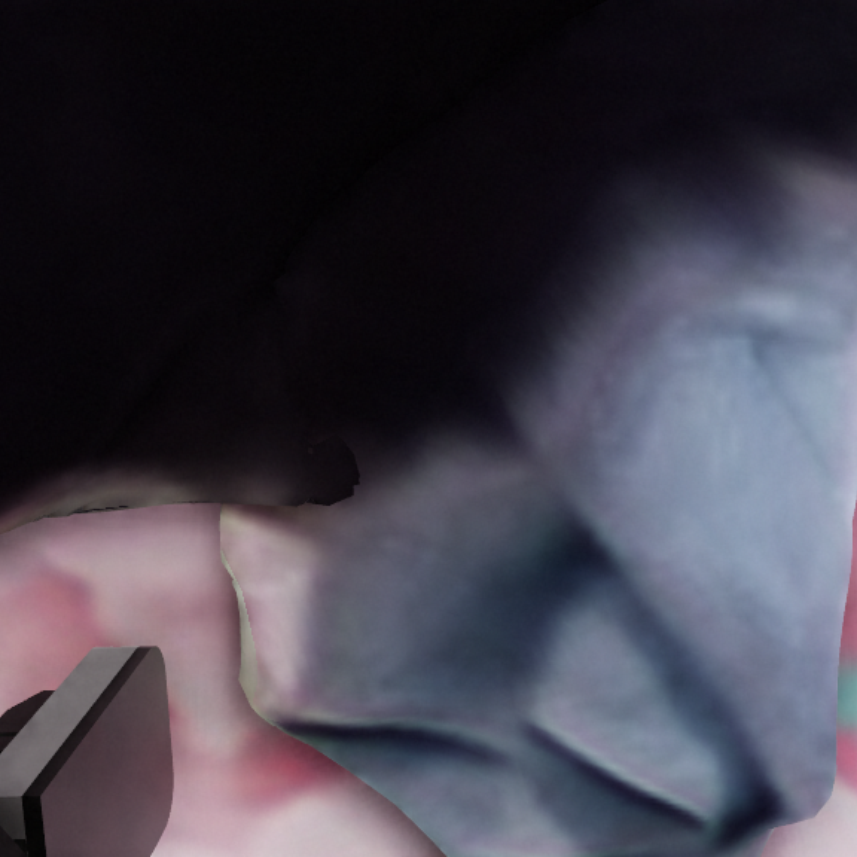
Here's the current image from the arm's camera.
To face point (854, 43) head-on, the hand should translate 1.5 inches to the right and 3.0 inches up.
Relative to the gripper, point (442, 395) is on the left.
The gripper's remaining advance to be level with point (442, 395) is 0.4 inches.
Relative to the camera, point (854, 43) sits at a depth of 5.8 inches.
